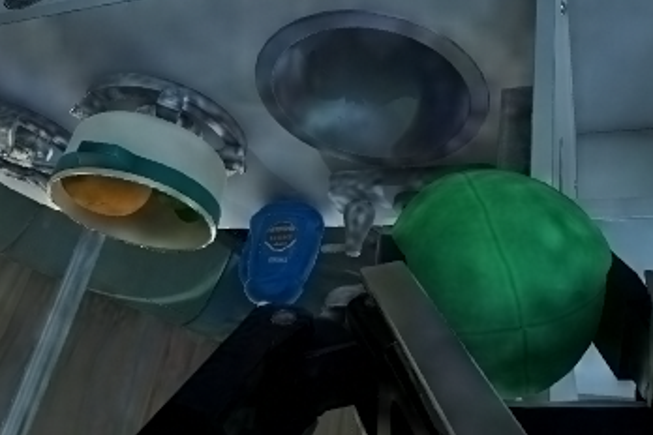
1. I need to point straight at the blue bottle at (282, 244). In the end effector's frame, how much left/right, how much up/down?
You'd move 12.5cm left and 14.8cm down.
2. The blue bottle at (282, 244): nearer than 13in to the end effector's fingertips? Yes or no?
No.
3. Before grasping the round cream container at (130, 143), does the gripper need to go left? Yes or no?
Yes.
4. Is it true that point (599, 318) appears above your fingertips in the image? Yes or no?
No.
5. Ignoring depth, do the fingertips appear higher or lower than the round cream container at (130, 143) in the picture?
In the picture, the fingertips appear lower than the round cream container at (130, 143).
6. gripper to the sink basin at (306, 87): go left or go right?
For the sink basin at (306, 87), it's left.
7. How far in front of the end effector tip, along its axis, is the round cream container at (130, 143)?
It's 24.9cm.
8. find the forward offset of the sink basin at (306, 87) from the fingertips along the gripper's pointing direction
I'd say 32.1cm.
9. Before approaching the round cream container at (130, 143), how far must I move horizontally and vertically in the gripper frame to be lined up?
You'd move 20.7cm left and 2.6cm down.
